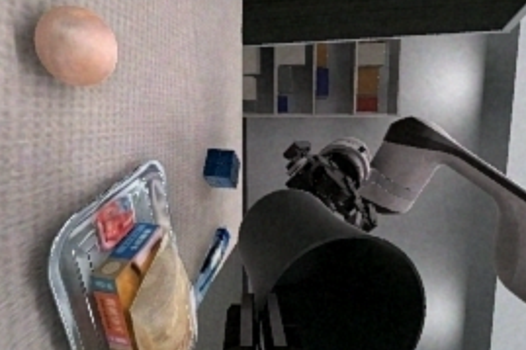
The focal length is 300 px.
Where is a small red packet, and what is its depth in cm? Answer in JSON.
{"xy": [118, 210], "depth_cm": 30.6}
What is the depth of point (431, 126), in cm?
48.8
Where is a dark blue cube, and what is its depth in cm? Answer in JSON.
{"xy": [218, 173], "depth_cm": 56.4}
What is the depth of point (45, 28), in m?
0.207
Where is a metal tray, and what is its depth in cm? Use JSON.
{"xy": [92, 349], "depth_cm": 29.0}
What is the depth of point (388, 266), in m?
0.173
